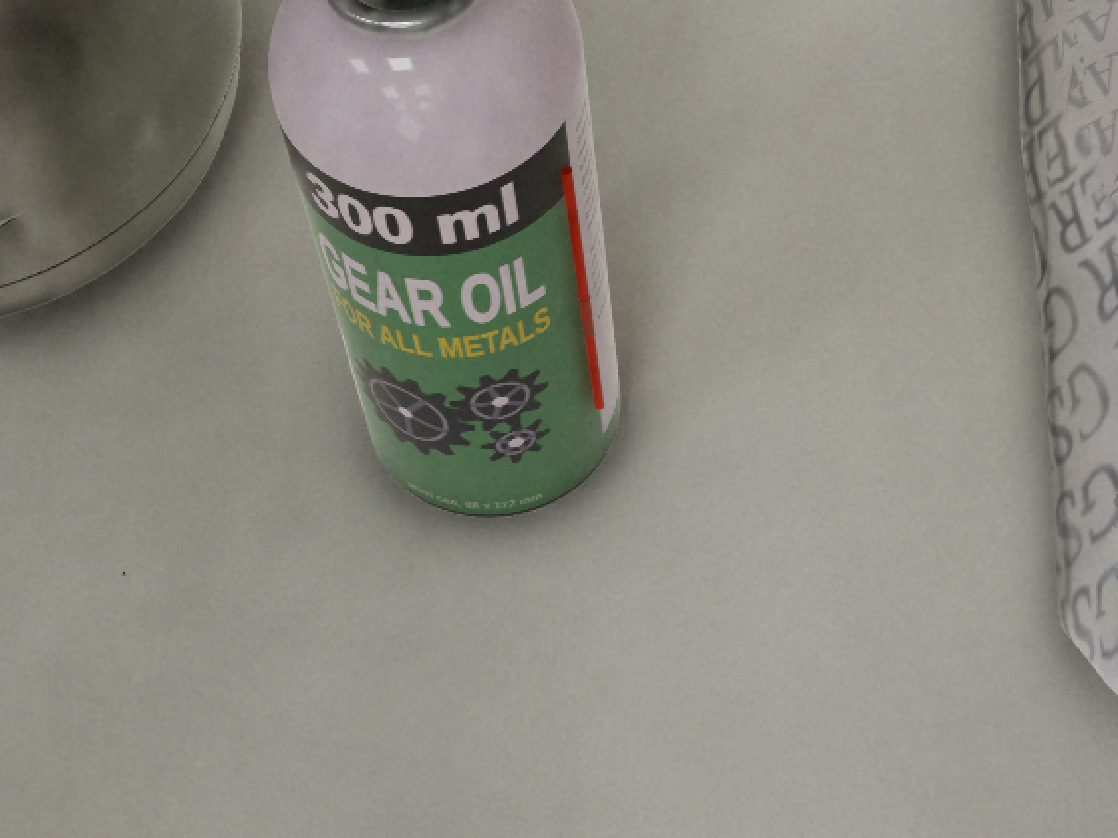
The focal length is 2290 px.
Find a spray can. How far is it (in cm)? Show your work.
Location: (495, 282)
Edge pixels: (308, 223), (597, 192)
Size in the image = √((597 − 308)² + (223 − 192)²) = 291 px
True size ≈ 6.1 cm
Distance from the camera = focal length × true size / size in the image = 2290 × 6.1 / 291 = 48.0 cm
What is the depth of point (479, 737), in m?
0.529
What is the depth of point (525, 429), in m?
0.524
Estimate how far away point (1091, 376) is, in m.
0.532
